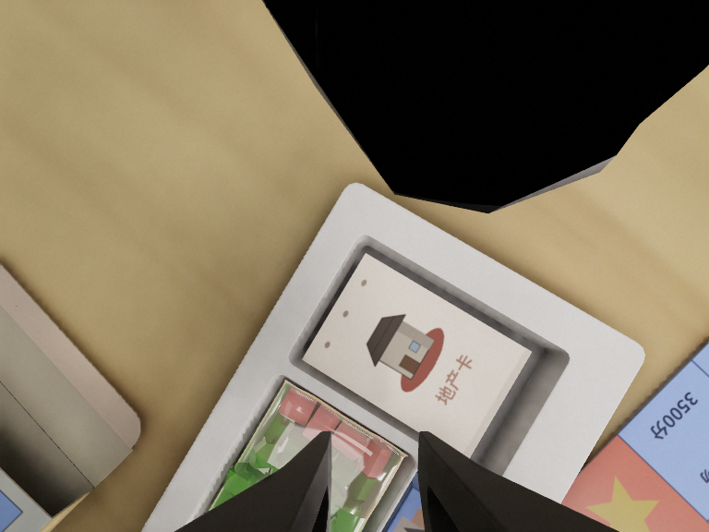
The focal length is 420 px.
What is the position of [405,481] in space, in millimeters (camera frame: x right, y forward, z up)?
(17, 137, -71)

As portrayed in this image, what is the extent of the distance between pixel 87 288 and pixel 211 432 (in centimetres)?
7.7

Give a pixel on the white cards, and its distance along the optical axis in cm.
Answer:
(376,357), 14.1 cm

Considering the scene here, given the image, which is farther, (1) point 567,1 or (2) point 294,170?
(2) point 294,170

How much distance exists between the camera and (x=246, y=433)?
15.1cm

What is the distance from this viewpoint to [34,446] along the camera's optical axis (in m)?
0.16

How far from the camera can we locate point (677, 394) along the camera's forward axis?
0.491ft

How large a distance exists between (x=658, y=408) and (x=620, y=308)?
1.48 inches

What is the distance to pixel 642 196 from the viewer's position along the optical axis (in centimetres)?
15.5

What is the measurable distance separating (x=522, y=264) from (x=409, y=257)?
0.05 m

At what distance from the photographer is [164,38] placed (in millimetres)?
165

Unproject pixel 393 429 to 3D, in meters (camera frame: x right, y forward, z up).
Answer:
(0.013, 0.138, -0.054)

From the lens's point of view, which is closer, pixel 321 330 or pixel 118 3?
pixel 321 330

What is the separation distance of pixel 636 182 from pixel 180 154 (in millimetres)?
173

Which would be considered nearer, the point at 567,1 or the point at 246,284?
the point at 567,1

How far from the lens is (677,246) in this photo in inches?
6.04

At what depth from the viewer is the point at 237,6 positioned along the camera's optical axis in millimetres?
164

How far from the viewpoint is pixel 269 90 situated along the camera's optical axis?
163 mm
